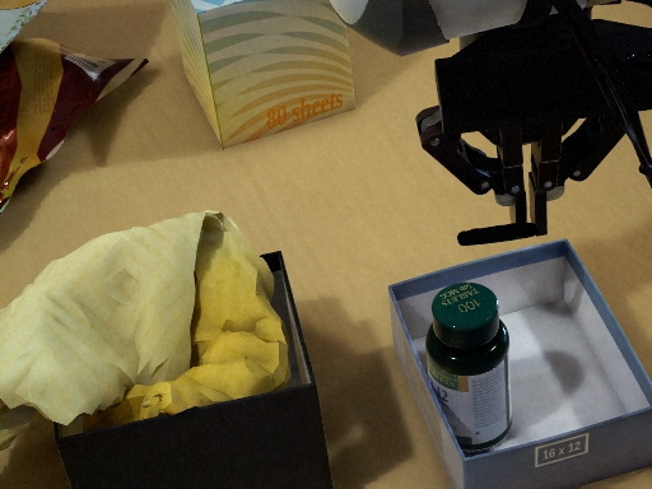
### What distance is there between the surface at column 110, row 143 and the surface at column 172, row 245? Use cm. Digits only.
33.0

### In terms of depth, which comes first from the camera: the surface at column 172, row 245 or the surface at column 175, row 9?
surface at column 172, row 245

### Measured from the camera, is the surface at column 321, row 340 farther than the surface at column 110, row 143? Return a boolean.
false

### In this picture, how far from the camera is the surface at column 620, row 261? Use cm. Digits only.
109.6

### camera to the surface at column 262, row 215 distance pls
Use cm. Digits only.
117.1

### Find the depth of the surface at column 1, row 29. Use cm. Digits only.
114.3

